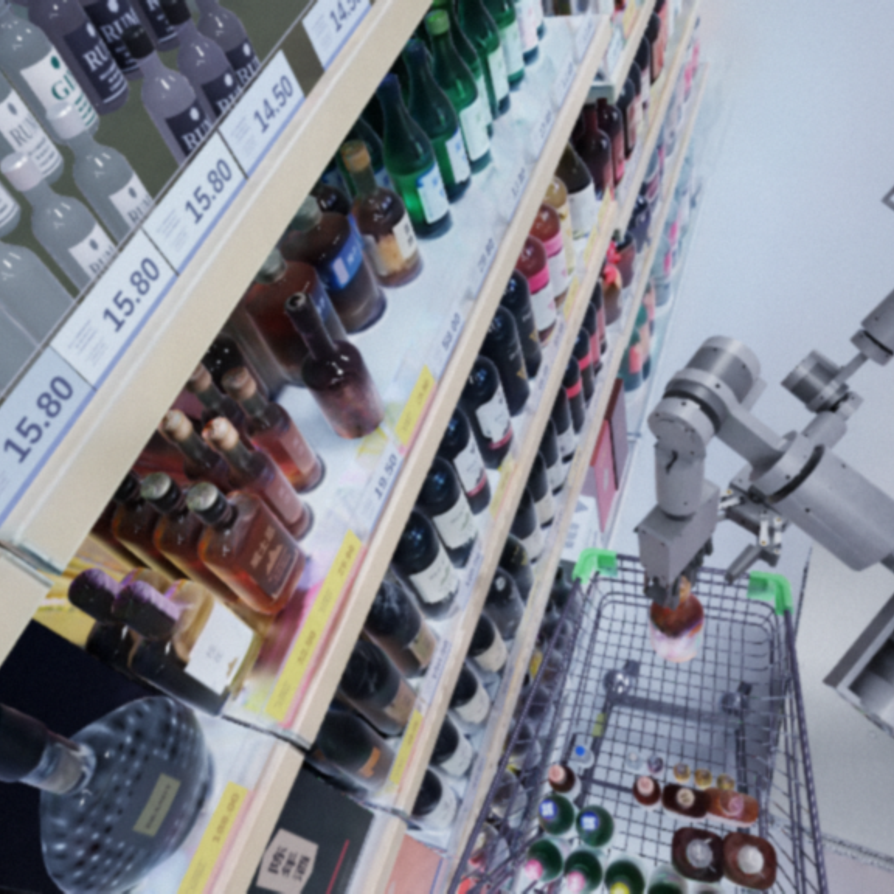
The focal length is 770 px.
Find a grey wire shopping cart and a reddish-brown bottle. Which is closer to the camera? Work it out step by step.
Grey wire shopping cart: pixel (602, 561), depth ≈ 139.1 cm
Reddish-brown bottle: pixel (666, 637), depth ≈ 102.3 cm
Compare the depths: 102.3 < 139.1
Closer: reddish-brown bottle
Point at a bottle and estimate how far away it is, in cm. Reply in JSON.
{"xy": [123, 773], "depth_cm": 57.4}
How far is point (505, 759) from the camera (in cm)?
114.9
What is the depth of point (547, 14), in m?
1.336
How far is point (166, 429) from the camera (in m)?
0.704
